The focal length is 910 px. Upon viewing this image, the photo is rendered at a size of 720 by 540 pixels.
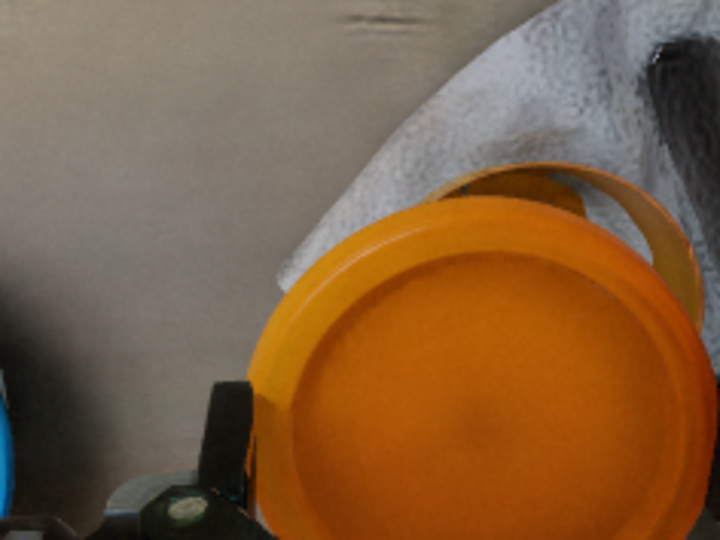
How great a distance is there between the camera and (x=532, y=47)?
213 mm

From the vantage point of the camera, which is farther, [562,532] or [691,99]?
[691,99]

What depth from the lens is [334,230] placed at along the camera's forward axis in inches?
9.15

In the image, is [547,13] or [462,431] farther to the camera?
[547,13]

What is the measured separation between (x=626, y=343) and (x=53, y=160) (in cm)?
14.3

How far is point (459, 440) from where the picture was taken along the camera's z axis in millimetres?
160

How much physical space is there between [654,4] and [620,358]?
4.26 inches

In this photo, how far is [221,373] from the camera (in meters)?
0.244

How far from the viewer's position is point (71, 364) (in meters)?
0.239

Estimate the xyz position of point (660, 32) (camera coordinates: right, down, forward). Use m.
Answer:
(0.074, -0.059, 0.227)

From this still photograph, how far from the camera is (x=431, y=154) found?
8.95 inches

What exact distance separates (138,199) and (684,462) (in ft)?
0.456

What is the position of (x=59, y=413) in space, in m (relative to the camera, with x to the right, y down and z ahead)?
(-0.081, 0.038, 0.243)

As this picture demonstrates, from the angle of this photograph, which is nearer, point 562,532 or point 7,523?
point 7,523

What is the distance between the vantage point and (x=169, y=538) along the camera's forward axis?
0.104 metres

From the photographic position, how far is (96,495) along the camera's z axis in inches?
9.89

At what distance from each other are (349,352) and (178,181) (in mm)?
94
